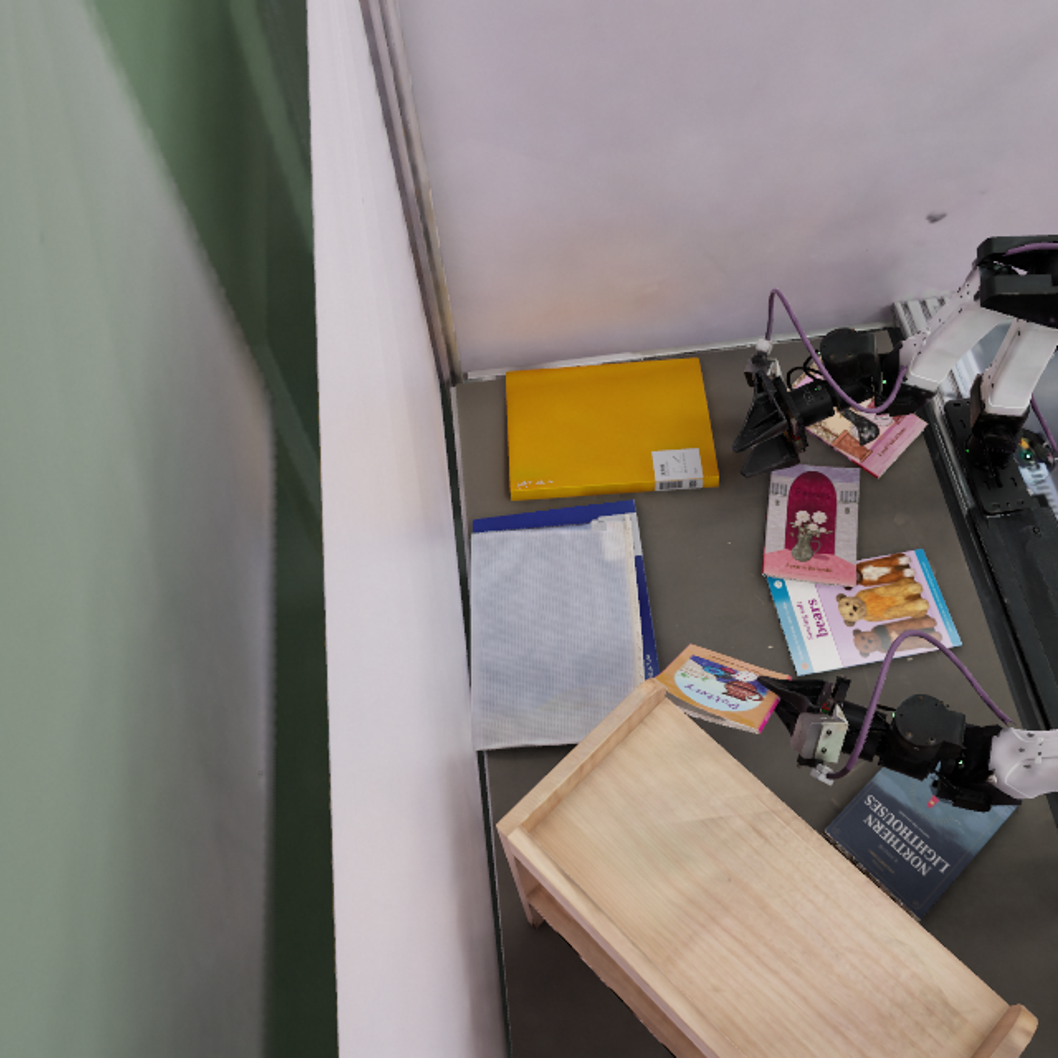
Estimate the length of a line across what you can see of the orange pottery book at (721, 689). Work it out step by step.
Real size ≈ 13.2 cm
Edge pixels: (663, 671), (775, 707)
Size in pixels = √((775 − 663)² + (707 − 671)²) = 118 px
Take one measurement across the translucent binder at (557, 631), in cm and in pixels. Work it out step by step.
Real size ≈ 23.8 cm
Edge pixels: (471, 638), (641, 626)
Size in pixels = √((641 − 471)² + (638 − 626)²) = 170 px
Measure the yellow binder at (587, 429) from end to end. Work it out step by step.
Real size ≈ 31.3 cm
Edge pixels: (507, 435), (710, 421)
Size in pixels = √((710 − 507)² + (435 − 421)²) = 203 px
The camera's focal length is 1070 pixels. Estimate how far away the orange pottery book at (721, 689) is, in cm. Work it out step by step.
Distance = focal length × real size / size in pixels = 1070 × 13.2 / 118 = 119.7 cm
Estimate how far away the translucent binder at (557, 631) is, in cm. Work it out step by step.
Distance = focal length × real size / size in pixels = 1070 × 23.8 / 170 = 149.8 cm
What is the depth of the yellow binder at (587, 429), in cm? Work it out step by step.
Distance = focal length × real size / size in pixels = 1070 × 31.3 / 203 = 165.0 cm
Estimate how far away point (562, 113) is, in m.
1.36
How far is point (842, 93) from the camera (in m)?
1.38
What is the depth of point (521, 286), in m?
1.63
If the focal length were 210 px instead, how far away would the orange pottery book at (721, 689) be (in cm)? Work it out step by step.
Distance = focal length × real size / size in pixels = 210 × 13.2 / 118 = 23.5 cm
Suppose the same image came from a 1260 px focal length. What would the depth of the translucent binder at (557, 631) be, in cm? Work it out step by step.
Distance = focal length × real size / size in pixels = 1260 × 23.8 / 170 = 176.4 cm
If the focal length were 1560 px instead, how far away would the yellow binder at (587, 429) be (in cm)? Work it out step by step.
Distance = focal length × real size / size in pixels = 1560 × 31.3 / 203 = 240.5 cm
